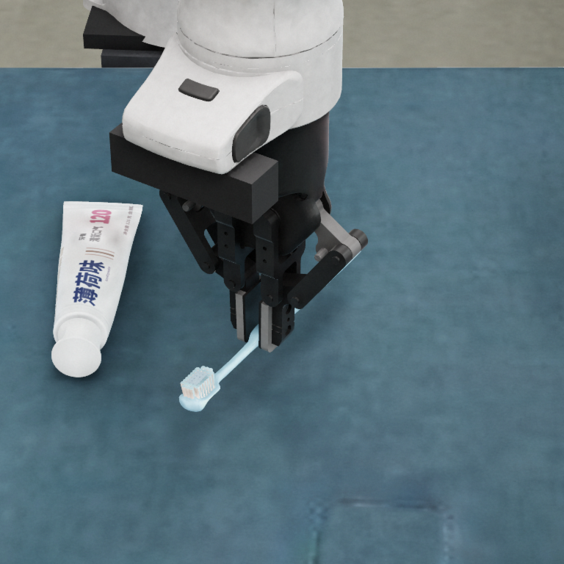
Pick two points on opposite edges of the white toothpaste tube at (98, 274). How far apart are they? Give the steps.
Actual size ~ 4.4 cm
Edge pixels: (58, 271), (124, 277)
Size in the image = sqrt((124 - 58)**2 + (277 - 271)**2) = 66 px
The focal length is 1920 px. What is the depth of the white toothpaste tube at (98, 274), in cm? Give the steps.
Distance = focal length * actual size / size in the image = 1920 * 4.4 / 66 = 128.0 cm
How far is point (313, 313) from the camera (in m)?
1.244
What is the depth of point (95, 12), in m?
1.545
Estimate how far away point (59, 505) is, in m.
1.109
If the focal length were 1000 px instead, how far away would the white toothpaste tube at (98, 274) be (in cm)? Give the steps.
Distance = focal length * actual size / size in the image = 1000 * 4.4 / 66 = 66.7 cm
